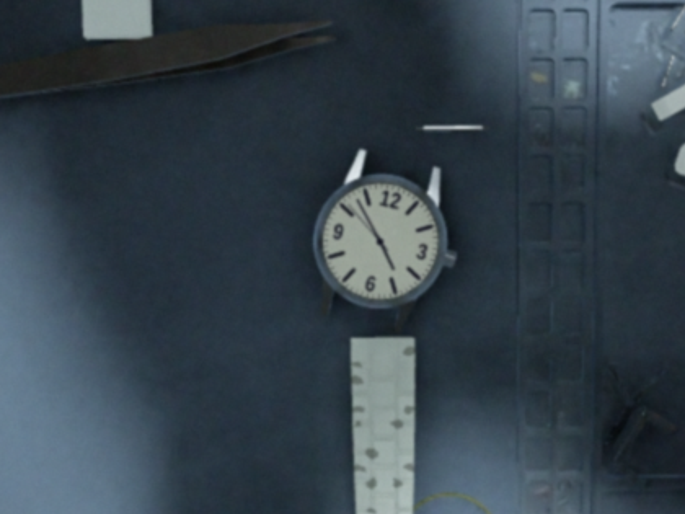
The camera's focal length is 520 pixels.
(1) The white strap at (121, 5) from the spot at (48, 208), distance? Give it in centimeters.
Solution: 5.8
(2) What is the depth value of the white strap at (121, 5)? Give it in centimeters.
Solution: 14.6
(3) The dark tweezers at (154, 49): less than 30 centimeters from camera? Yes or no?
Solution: yes
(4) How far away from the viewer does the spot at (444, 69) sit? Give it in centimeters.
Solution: 14.4
